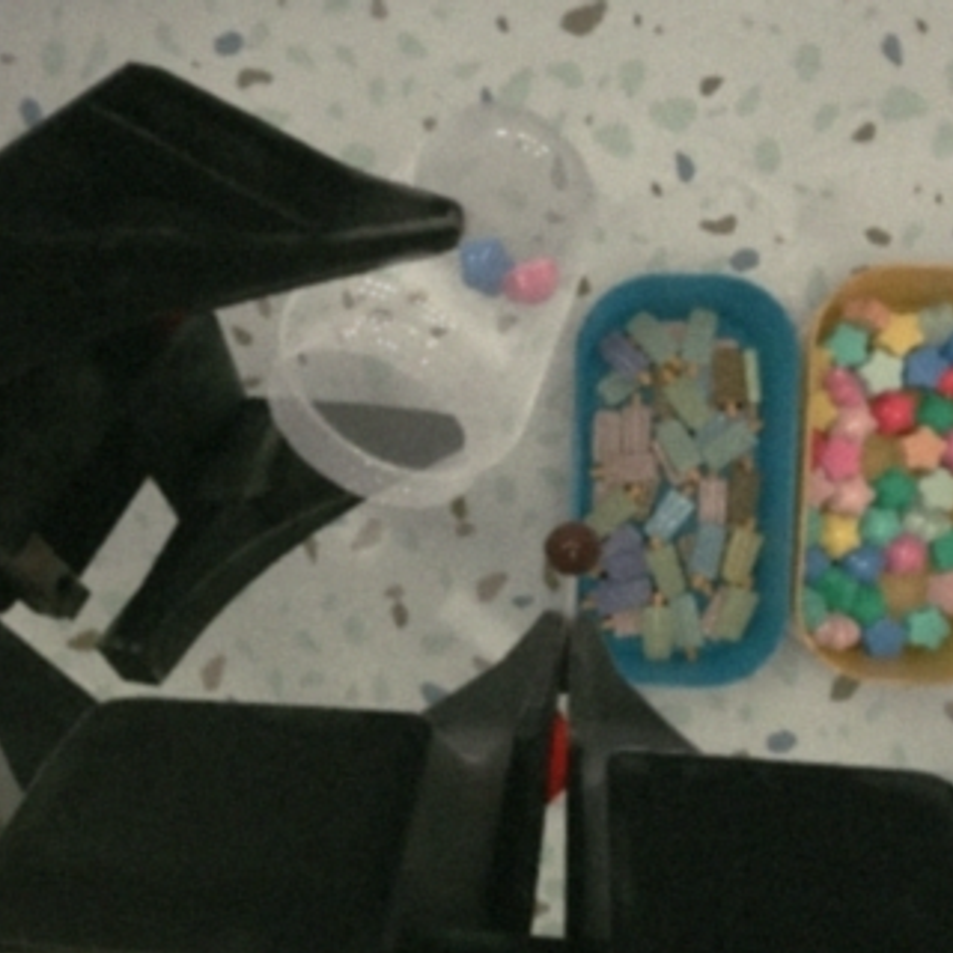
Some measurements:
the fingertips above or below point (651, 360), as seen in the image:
Below.
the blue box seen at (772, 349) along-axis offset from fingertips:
19.3 cm.
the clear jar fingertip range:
6.7 cm.
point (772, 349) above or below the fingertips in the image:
Above.
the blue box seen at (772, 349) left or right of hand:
Right.
